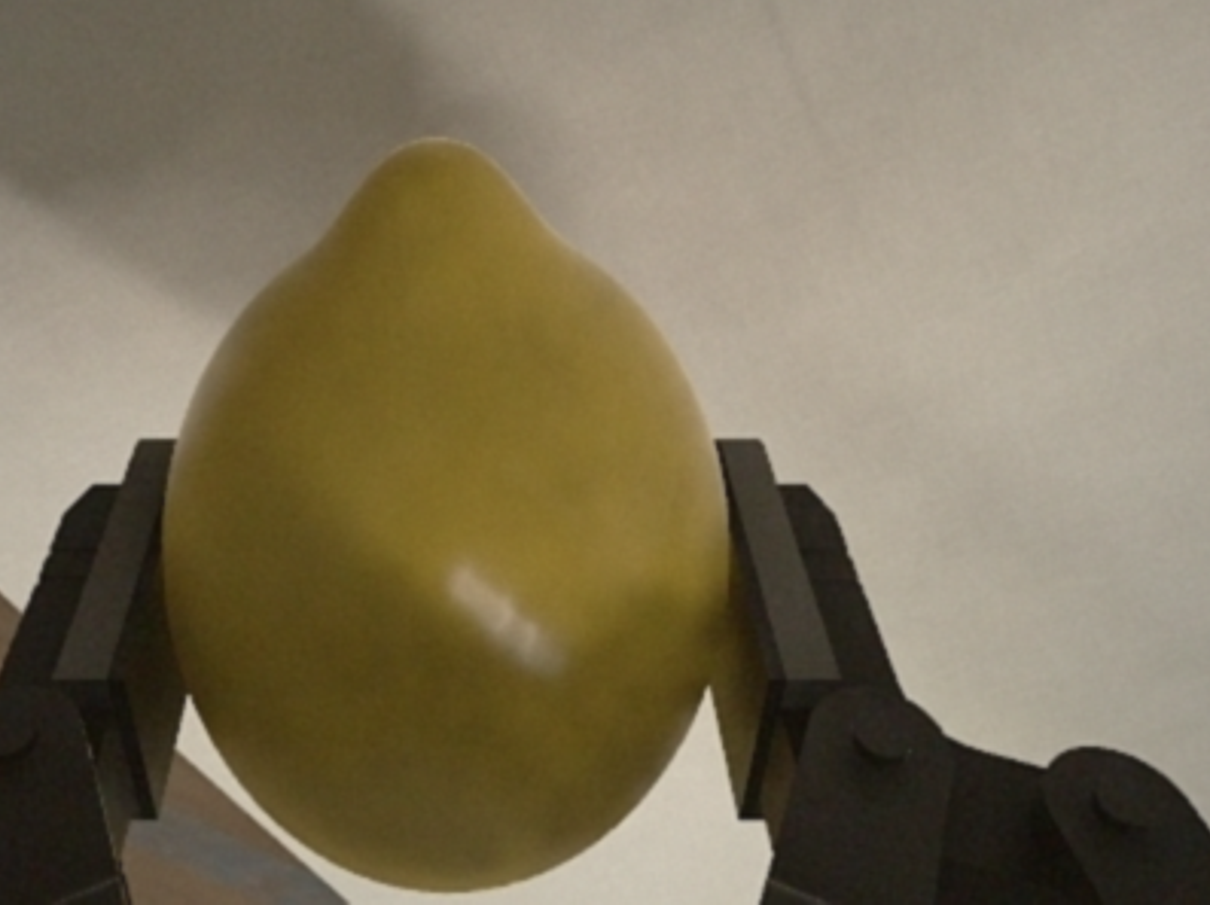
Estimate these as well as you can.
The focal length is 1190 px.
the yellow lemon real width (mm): 61
